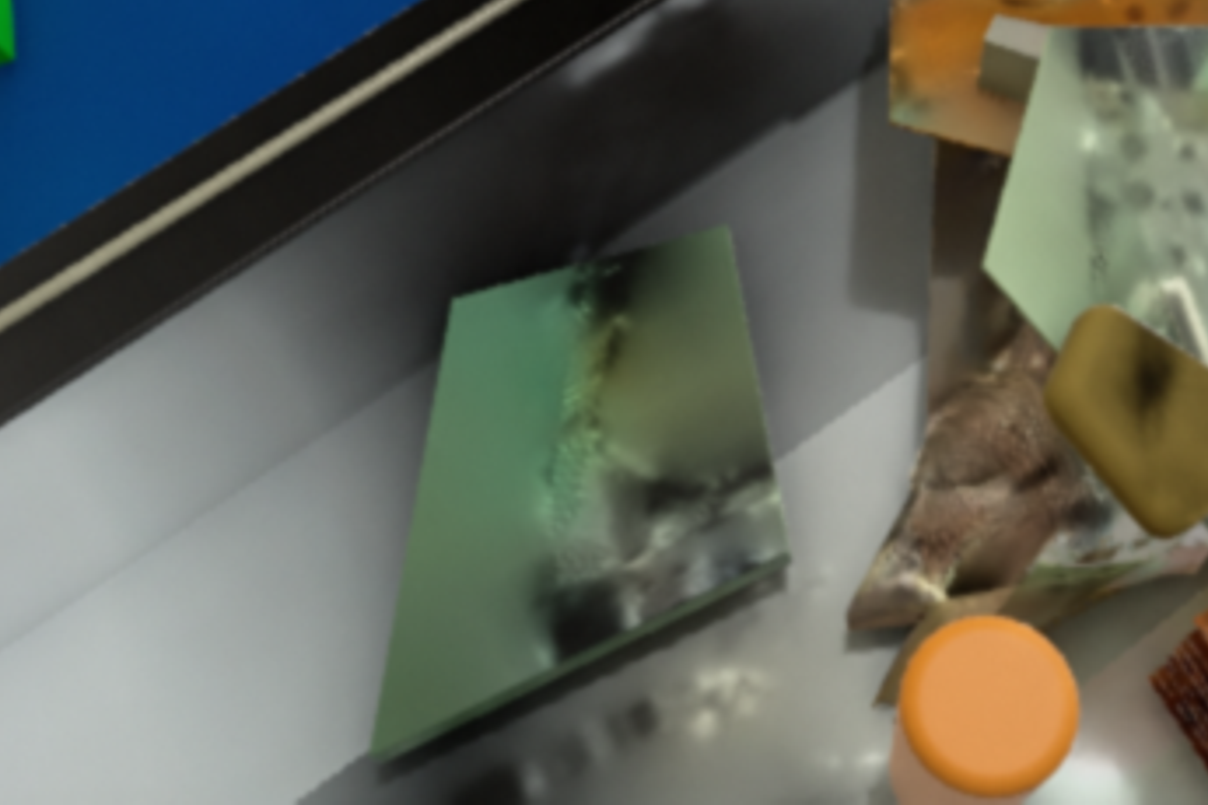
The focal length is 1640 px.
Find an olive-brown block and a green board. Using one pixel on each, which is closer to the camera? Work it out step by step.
Olive-brown block: pixel (1136, 372), depth ≈ 37.8 cm
Green board: pixel (639, 376), depth ≈ 52.6 cm
Comparison: 37.8 < 52.6
Closer to the camera: olive-brown block
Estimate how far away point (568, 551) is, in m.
0.505
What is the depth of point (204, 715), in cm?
51.8
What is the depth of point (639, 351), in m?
0.529
